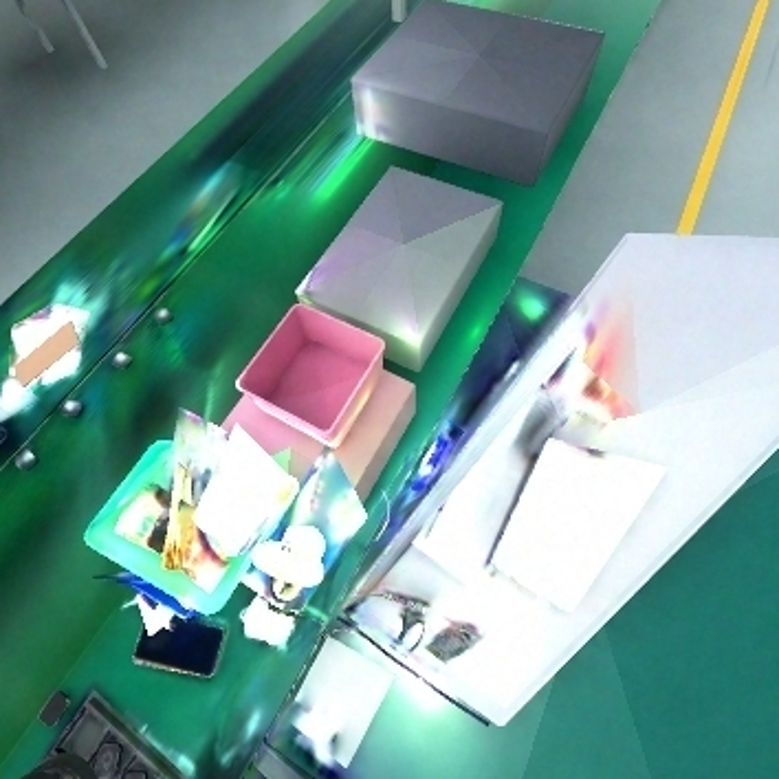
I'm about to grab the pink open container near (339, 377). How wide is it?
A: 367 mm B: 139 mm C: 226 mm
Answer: C
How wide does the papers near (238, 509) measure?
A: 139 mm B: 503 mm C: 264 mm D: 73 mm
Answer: A
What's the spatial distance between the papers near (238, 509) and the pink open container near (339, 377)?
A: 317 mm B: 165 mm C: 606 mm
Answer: A
